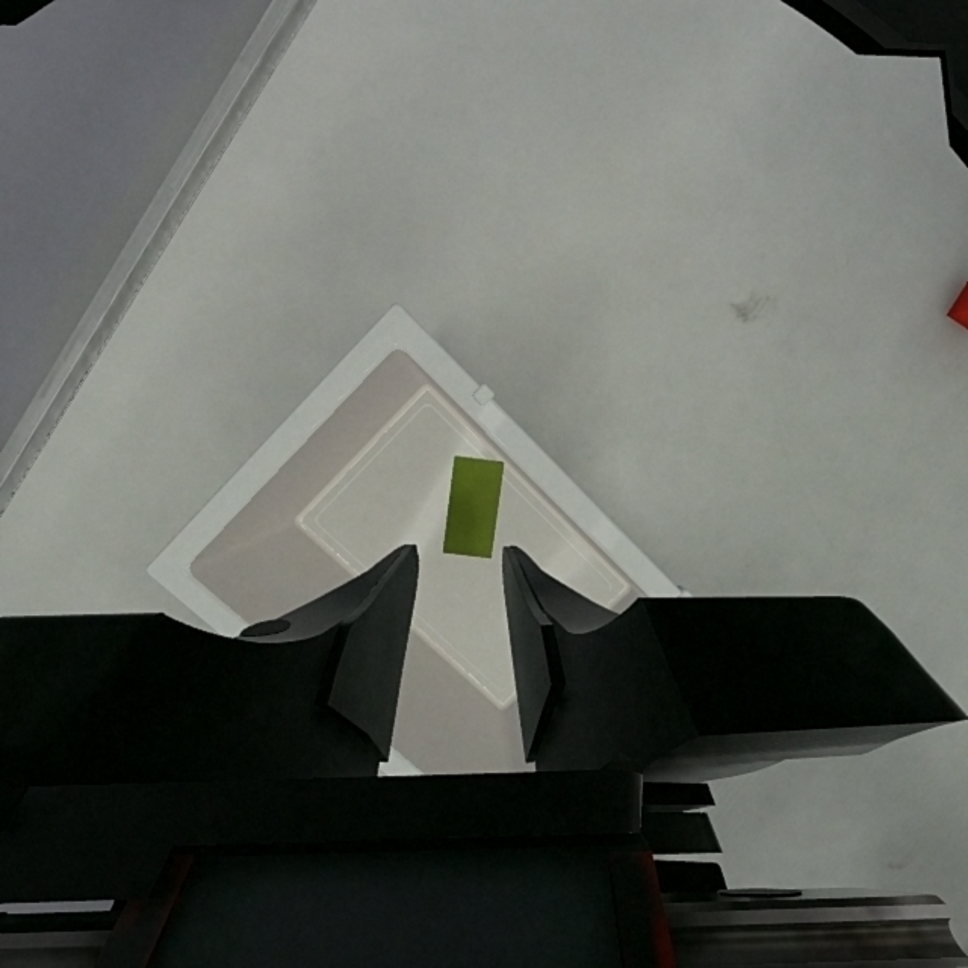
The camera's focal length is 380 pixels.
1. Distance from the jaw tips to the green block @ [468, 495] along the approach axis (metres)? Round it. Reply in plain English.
About 0.05 m.
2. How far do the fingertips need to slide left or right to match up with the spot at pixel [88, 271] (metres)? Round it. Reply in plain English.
0.24 m to the left to line up with the spot at pixel [88, 271].
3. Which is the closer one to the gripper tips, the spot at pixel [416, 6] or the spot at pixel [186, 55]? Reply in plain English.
the spot at pixel [416, 6]
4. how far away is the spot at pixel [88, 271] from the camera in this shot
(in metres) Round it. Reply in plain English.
The camera is 0.24 m from the spot at pixel [88, 271].
